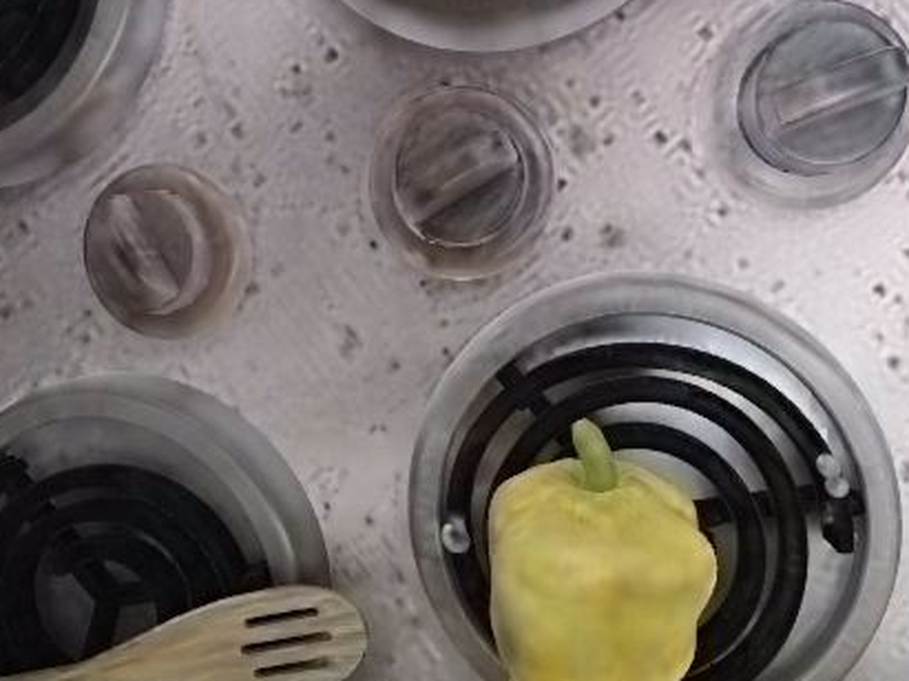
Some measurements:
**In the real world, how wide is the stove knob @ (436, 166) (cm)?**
I'd say 3.6 cm.

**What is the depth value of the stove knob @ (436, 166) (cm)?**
It's about 14.1 cm away.

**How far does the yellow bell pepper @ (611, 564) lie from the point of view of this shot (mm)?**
Close to 99 mm.

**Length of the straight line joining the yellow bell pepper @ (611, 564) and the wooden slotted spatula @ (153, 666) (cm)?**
It comes to 14.7 cm.

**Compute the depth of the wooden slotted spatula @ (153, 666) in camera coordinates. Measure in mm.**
Looks like 160 mm.

